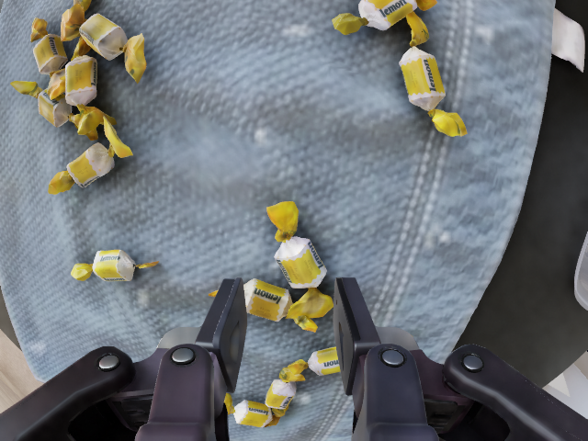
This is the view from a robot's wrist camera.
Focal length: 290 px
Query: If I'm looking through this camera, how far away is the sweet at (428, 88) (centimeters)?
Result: About 9.3 cm.
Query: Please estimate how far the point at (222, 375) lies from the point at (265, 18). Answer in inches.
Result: About 5.1 in.
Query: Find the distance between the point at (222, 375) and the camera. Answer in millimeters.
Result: About 68 mm.
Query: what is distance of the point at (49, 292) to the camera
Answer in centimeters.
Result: About 14.3 cm.
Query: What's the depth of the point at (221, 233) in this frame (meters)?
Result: About 0.127 m.
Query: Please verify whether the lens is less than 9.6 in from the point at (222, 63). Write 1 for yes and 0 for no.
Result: 1
